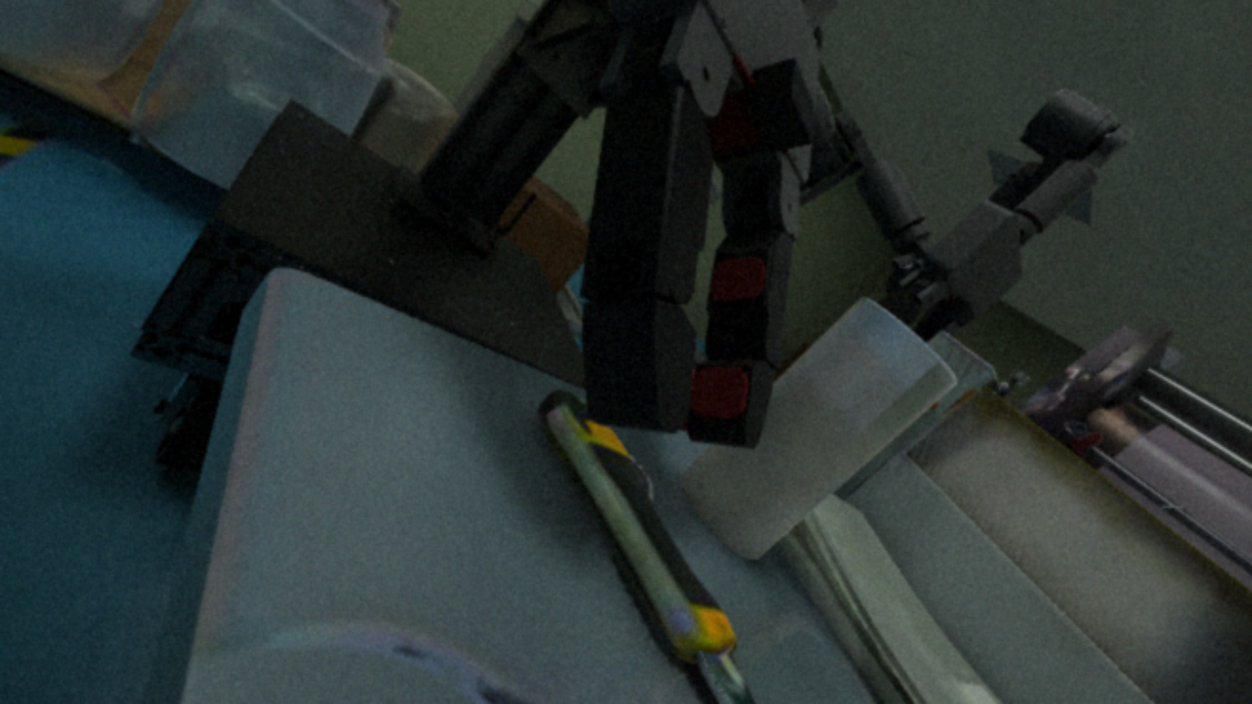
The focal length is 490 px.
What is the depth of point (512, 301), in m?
0.850
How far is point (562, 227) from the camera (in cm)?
172.0
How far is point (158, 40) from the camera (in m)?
1.104
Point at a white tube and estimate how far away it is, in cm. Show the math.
Position in the image: (813, 432)
Opposite edges: (711, 532), (914, 334)
Size in pixels = sqrt((914 - 711)**2 + (532 - 334)**2) = 284 px
True size ~ 18.0 cm
Distance from the camera = focal length * true size / size in pixels = 490 * 18.0 / 284 = 31.1 cm
